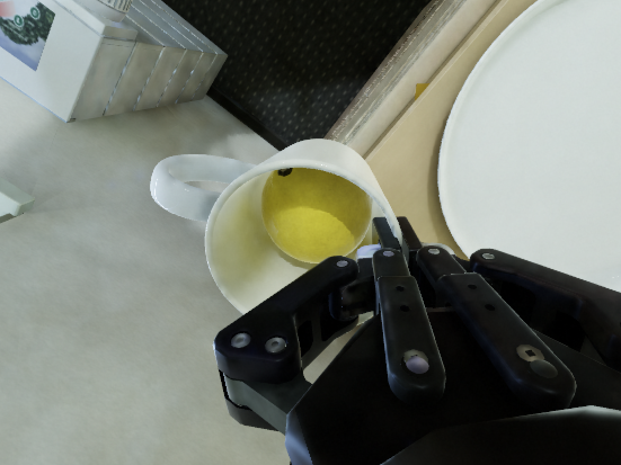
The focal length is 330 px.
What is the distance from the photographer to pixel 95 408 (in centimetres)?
23.8

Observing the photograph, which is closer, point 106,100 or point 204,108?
point 106,100

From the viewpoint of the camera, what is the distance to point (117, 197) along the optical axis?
0.398 m

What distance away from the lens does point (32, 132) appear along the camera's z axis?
38.9 centimetres

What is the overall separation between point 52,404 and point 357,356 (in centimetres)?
24.1

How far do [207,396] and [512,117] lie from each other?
0.341 meters

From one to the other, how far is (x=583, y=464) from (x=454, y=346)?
0.050m

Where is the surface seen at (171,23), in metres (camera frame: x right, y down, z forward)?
(-0.268, -0.409, 0.651)

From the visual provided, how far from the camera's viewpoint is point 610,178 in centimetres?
26.4

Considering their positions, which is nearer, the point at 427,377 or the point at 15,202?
the point at 427,377

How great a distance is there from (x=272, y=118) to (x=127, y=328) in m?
0.807

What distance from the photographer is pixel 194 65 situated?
652 millimetres

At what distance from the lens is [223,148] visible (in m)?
0.690

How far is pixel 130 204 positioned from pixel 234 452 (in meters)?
0.289

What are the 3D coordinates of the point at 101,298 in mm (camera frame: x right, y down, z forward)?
(-179, 57, 297)

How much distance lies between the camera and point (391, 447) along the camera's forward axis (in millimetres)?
63

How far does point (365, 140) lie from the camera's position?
31.4cm

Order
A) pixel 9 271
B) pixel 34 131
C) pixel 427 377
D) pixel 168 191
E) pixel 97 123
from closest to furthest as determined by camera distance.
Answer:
1. pixel 427 377
2. pixel 168 191
3. pixel 9 271
4. pixel 34 131
5. pixel 97 123

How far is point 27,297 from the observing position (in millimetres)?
262

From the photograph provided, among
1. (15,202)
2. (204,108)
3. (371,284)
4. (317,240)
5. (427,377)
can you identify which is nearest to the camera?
(427,377)

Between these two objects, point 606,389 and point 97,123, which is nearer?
point 606,389

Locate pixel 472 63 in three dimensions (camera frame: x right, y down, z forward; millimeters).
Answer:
(126, -131, 248)

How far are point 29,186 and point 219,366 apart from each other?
357 mm
